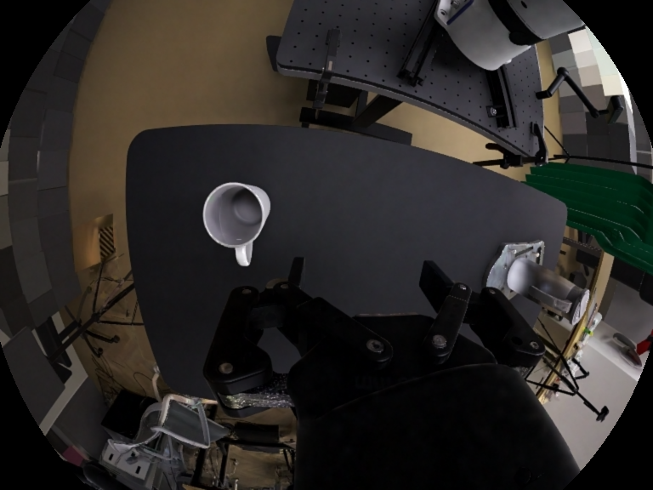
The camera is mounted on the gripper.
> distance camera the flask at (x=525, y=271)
440 mm.
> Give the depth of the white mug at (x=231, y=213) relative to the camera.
382 mm.
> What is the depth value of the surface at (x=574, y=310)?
279 mm.
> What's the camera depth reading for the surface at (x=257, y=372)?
65 mm.
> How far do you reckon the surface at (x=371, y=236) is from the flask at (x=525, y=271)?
427 mm.
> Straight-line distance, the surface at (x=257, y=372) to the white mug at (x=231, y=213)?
360 mm.
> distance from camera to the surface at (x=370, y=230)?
440 mm.
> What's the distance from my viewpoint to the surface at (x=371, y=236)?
443 mm.
